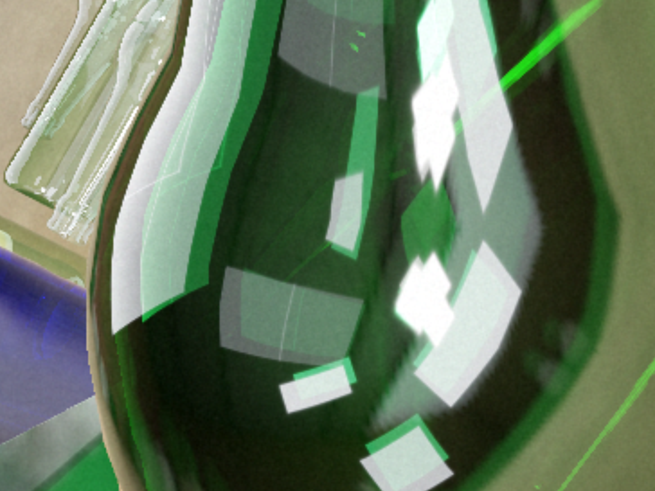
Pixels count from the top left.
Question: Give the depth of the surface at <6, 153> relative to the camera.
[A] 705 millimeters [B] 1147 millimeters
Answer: [A] 705 millimeters

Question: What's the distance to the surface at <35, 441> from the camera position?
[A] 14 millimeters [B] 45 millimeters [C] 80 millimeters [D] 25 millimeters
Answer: [C] 80 millimeters

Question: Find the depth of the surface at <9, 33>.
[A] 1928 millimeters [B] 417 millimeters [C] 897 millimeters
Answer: [C] 897 millimeters

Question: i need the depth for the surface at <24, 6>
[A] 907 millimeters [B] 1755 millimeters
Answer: [A] 907 millimeters

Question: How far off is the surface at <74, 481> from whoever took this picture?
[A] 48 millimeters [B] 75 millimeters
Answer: [B] 75 millimeters

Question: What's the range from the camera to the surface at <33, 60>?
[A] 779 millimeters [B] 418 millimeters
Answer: [A] 779 millimeters

